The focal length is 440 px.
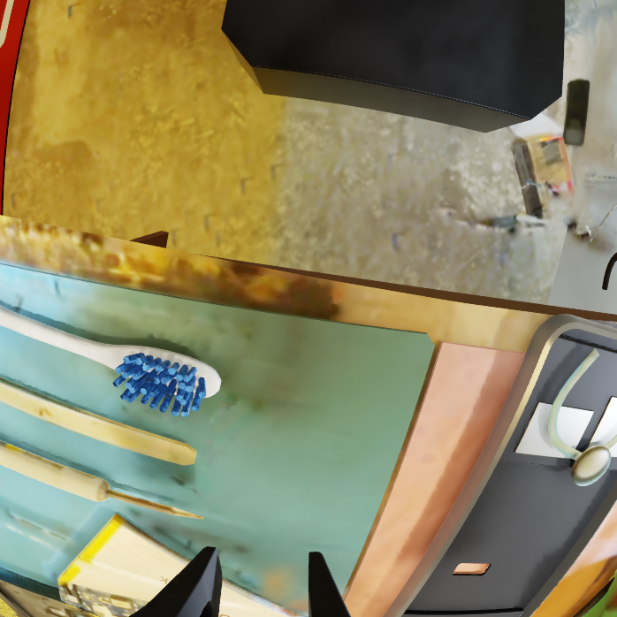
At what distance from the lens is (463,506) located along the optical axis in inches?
4.90

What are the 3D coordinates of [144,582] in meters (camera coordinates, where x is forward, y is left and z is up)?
(0.137, 0.062, -0.106)

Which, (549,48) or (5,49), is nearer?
(549,48)

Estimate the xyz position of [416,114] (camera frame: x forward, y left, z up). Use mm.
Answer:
(791, -218, 384)

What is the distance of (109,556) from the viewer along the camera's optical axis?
0.437ft

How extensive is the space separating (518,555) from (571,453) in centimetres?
5.4

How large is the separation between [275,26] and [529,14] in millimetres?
455

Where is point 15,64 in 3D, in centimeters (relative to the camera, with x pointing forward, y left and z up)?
(79.9, 74.7, 58.8)

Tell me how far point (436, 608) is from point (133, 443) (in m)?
0.135

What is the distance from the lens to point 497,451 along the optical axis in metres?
0.117

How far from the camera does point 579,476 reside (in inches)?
4.63

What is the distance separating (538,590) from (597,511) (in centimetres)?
4.7

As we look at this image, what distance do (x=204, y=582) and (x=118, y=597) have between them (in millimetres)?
91

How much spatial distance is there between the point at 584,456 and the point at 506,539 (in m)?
0.045

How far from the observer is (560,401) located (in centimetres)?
11.2

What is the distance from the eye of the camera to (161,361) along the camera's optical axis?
4.28 inches

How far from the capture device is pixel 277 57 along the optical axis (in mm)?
606

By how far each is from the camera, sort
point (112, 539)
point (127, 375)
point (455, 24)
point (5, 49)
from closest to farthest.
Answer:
1. point (127, 375)
2. point (112, 539)
3. point (455, 24)
4. point (5, 49)

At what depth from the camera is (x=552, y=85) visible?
0.612 m

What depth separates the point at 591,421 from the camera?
0.118 m

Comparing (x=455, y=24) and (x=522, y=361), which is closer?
(x=522, y=361)

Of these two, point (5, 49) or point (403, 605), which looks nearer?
point (403, 605)

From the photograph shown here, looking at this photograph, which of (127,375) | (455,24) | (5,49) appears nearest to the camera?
(127,375)
